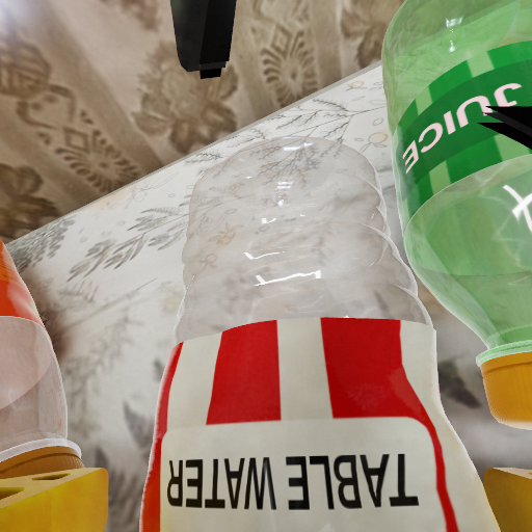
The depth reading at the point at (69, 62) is 17.0 cm.
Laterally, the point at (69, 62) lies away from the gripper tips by 11.2 cm to the left.
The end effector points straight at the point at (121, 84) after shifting 9.2 cm to the left and 16.4 cm up.
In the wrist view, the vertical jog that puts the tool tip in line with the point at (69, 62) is 16.6 cm up.
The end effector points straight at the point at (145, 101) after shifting 8.1 cm to the left and 16.0 cm up.
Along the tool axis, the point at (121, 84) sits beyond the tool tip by 10.4 cm.
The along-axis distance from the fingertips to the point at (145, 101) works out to 11.5 cm.
